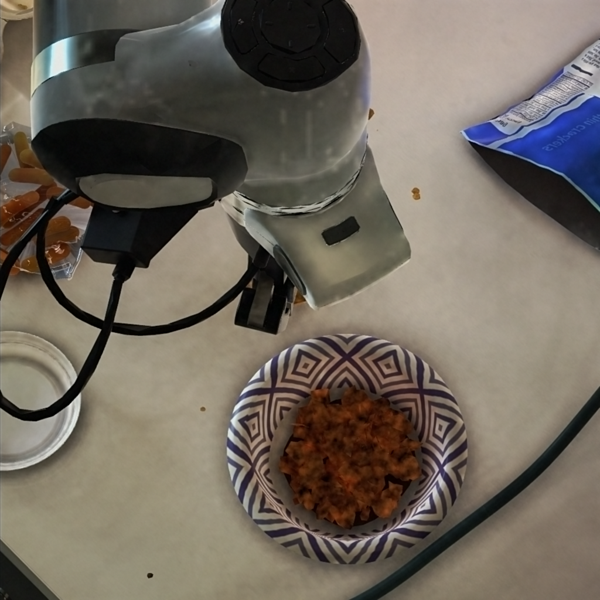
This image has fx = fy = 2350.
The distance from the camera to the patterned paper bowl at column 364, row 430 is 1.47 m.
Weighing the point at column 401, row 361 against the point at column 67, row 44 for camera distance, the nearer is the point at column 67, row 44.
From the viewpoint of this photo, the point at column 212, row 205 is 1.34 m away.
From where the picture was taken, the point at column 593, row 125 is about 1.50 m away.
The real-world distance between the patterned paper bowl at column 364, row 430 and the point at column 212, row 205 is approximately 0.21 m.
